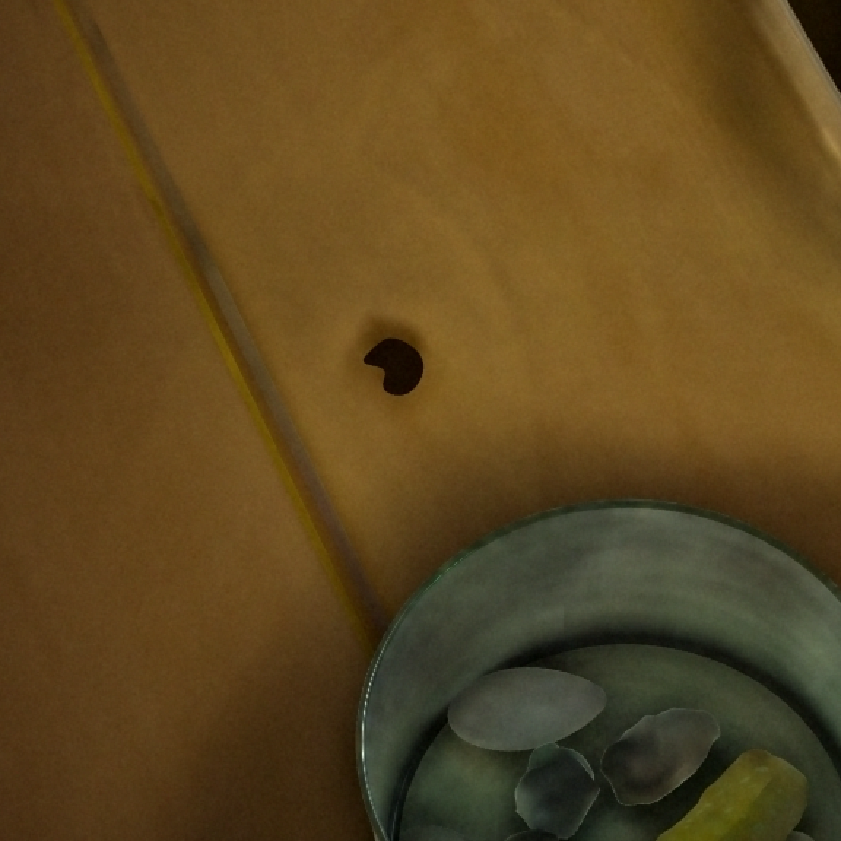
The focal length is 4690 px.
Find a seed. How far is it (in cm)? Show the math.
Location: (521, 705)
Edges: (448, 714), (605, 701)
Size in the image = sqrt((605 - 448)^2 + (714 - 701)^2) = 158 px
Real size ≈ 1.9 cm
Distance = focal length * real size / size in the image = 4690 * 1.9 / 158 = 56.4 cm
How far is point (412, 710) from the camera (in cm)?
55.3
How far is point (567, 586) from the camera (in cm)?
55.7
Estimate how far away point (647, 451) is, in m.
0.582
